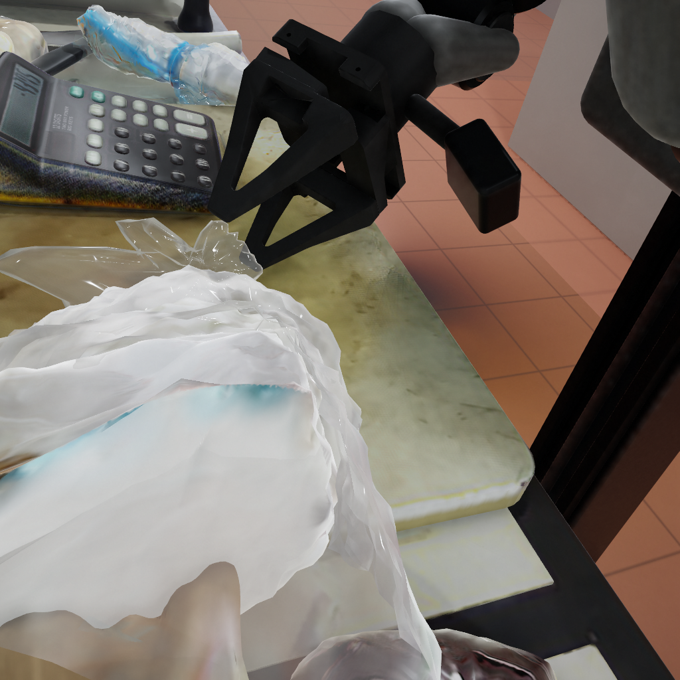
Say which is nearer to the lens: the surface at (100, 445) or the surface at (199, 12). -> the surface at (100, 445)
Judging from the image, how far is the surface at (491, 216) from the surface at (155, 460)? -> 25.8 cm
So is the surface at (155, 460) further from the camera than 10 cm, would you say? True or false? -> true
I want to know how far the surface at (235, 411) is from the camera. -> 15.7 cm
What is the distance between the camera and the surface at (637, 447)? -> 76.0 cm
